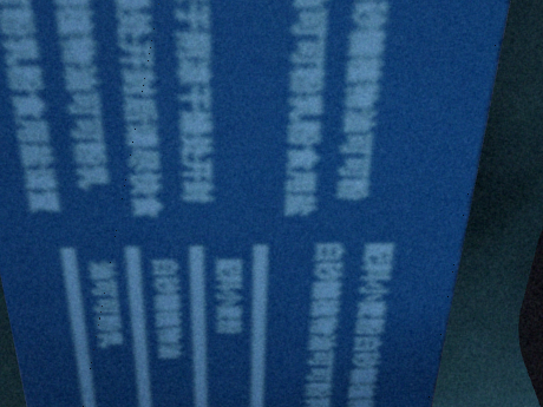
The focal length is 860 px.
the spot at (190, 80) camera distance - 79 mm
the spot at (216, 50) camera distance - 77 mm
the spot at (235, 280) camera distance - 94 mm
the spot at (125, 209) camera distance - 88 mm
the spot at (19, 217) camera distance - 88 mm
the spot at (169, 66) camera distance - 78 mm
